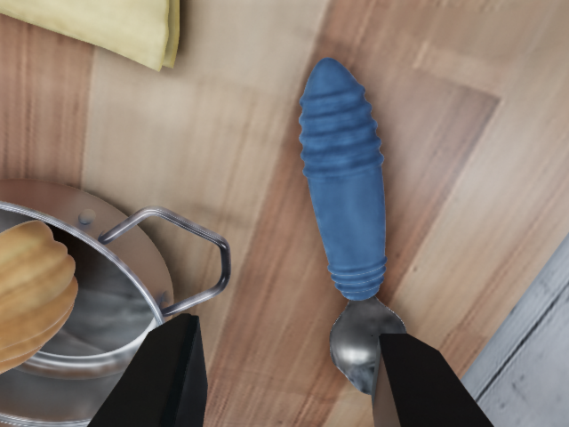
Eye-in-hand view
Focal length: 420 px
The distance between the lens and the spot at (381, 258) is 0.138 meters.
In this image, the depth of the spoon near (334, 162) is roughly 0.120 meters.
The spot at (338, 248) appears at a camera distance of 0.133 meters.
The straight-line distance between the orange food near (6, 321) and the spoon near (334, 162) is 0.100 meters.
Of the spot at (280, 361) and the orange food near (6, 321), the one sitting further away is the spot at (280, 361).
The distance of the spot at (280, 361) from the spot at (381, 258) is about 0.072 meters.
